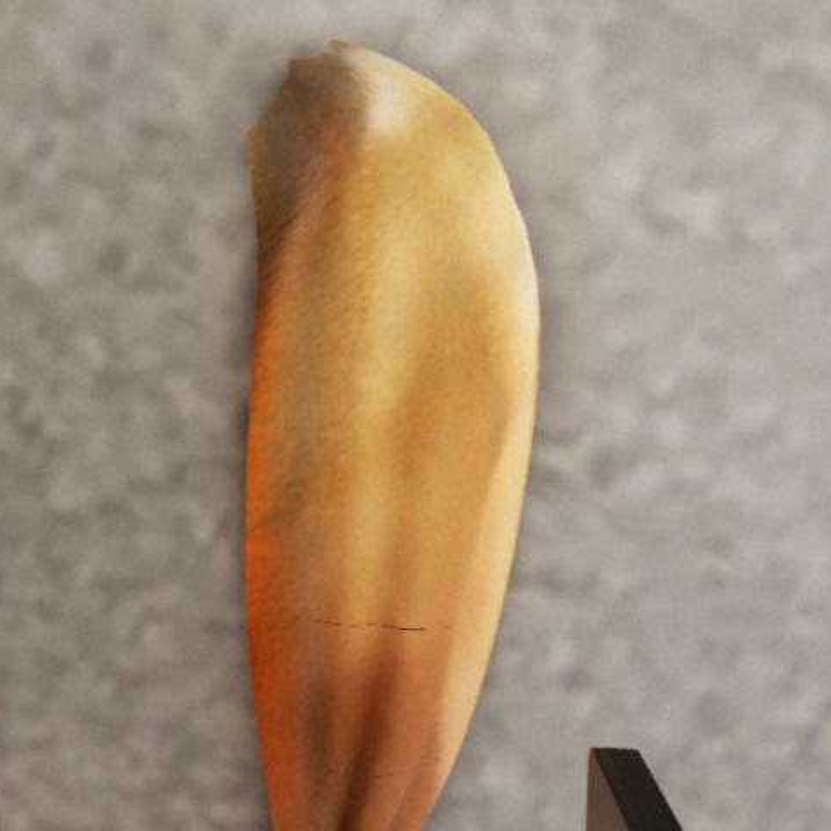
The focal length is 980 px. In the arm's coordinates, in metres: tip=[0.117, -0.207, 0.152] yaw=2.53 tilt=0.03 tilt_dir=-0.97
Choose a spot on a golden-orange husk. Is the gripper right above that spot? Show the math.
Golden-orange husk: at (388, 154)
Going straight down, the gripper lands at: (352, 568)
Gap right in the picture ≈ 0.009 m
Gap up in the picture ≈ 0.111 m
Picture right, in the arm's axes = (cos(yaw), sin(yaw)) = (cos(2.53), sin(2.53)) = (-0.819, 0.574)
Picture up, in the arm's axes = (-sin(yaw), cos(yaw)) = (-0.574, -0.819)
Move = gap right · picture right + gap up · picture up = 0.009 · (-0.819, 0.574) + 0.111 · (-0.574, -0.819) = (-0.071, -0.086) m
Goal = tip + move = (0.117, -0.207) + (-0.071, -0.086) = (0.046, -0.293) m
Distance to move = √((-0.071)² + (-0.086)²) = 0.112 m
Lined up (within 0.02 m)? 0.112 ≥ 0.02, so no
